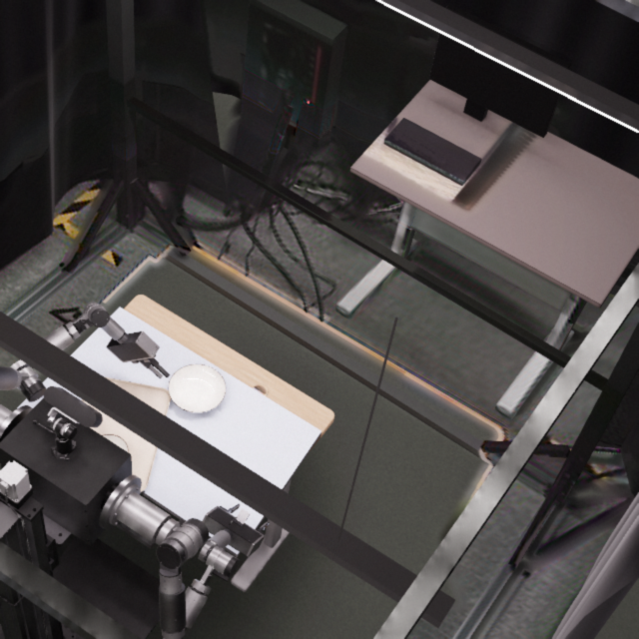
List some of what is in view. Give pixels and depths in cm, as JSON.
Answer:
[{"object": "white plate", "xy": [188, 388], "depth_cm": 395.0}]

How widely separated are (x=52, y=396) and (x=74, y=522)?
364 millimetres

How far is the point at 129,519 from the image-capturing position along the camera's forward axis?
3169 mm

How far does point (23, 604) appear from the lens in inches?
133.15

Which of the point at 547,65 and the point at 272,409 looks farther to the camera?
the point at 272,409

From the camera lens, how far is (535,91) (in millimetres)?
4409

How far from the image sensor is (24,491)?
303.1 centimetres

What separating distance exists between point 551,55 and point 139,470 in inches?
77.52

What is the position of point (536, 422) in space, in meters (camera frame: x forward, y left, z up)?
(2.296, -0.396, -0.189)

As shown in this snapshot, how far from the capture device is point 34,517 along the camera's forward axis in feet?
10.018

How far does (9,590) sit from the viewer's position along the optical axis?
326.0 centimetres

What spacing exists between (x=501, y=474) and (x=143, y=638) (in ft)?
6.376

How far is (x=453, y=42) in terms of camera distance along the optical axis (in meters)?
4.469

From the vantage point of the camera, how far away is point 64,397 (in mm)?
3085

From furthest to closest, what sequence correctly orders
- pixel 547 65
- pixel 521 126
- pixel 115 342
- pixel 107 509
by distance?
pixel 521 126 > pixel 115 342 > pixel 107 509 > pixel 547 65

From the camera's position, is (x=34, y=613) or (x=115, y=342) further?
(x=115, y=342)

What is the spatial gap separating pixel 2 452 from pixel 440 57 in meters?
2.248

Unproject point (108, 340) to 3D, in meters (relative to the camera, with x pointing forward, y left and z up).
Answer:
(4.034, 0.677, -0.069)
